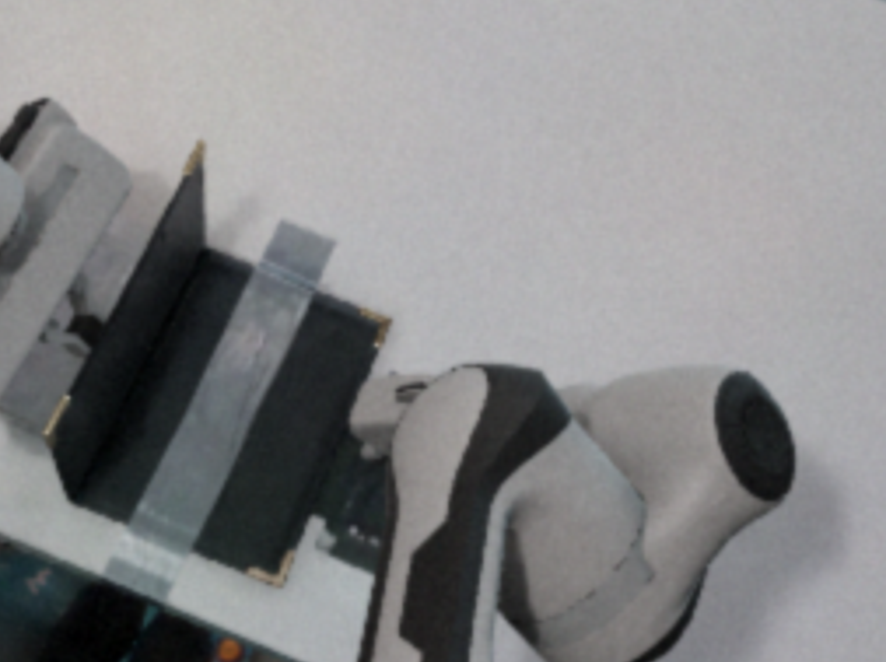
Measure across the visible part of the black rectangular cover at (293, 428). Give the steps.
Actual size ≈ 22.7 cm
Endpoints: (236, 570), (346, 301)
Apparent size = sqrt((346 - 236)^2 + (570 - 301)^2) = 291 px
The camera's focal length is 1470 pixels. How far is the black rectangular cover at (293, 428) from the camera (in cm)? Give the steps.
Distance = focal length * actual size / apparent size = 1470 * 22.7 / 291 = 114.7 cm
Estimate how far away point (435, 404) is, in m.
0.734
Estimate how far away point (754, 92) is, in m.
1.326
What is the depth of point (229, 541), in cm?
107.1
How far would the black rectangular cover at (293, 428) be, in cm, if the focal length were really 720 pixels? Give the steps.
Distance = focal length * actual size / apparent size = 720 * 22.7 / 291 = 56.2 cm
